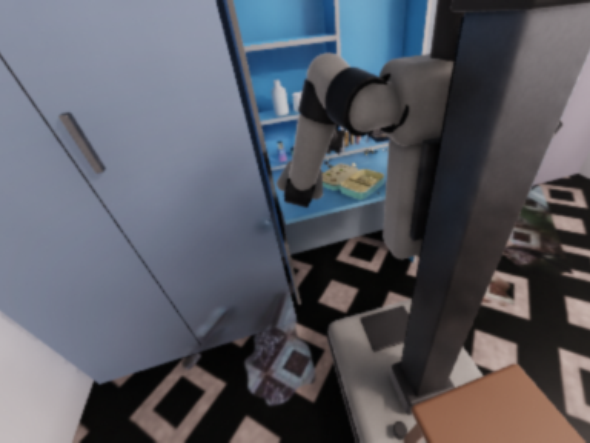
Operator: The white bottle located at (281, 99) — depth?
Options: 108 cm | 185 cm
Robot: 108 cm
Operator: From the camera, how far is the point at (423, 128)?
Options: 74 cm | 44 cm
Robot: 44 cm
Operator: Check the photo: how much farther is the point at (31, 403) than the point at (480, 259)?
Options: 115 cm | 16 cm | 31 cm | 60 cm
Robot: 60 cm
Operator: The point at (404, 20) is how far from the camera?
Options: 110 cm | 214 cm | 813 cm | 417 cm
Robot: 110 cm
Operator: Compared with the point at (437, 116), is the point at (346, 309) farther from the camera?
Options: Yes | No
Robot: Yes
